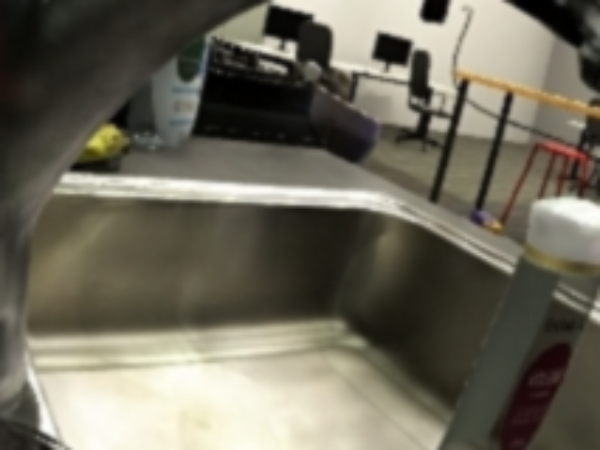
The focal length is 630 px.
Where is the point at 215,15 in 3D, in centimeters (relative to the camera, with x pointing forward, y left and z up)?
(15.3, 2.1, 5.3)

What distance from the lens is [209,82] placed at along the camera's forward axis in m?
0.69

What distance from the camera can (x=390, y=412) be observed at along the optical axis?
0.49 meters

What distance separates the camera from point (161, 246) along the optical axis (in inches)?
18.78

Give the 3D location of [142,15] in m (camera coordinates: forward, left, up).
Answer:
(0.143, 0.038, 0.050)

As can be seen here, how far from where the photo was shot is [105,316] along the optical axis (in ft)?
1.55

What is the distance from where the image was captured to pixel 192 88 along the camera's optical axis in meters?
0.61

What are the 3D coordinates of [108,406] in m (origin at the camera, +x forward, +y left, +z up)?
(0.412, 0.130, -0.128)

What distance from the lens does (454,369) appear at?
523 millimetres

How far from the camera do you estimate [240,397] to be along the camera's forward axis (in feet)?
1.53

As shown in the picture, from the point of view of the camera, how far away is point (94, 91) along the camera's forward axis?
0.15 m

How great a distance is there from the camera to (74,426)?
1.253 ft

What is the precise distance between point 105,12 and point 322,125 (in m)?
0.68

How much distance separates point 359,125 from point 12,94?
726 mm
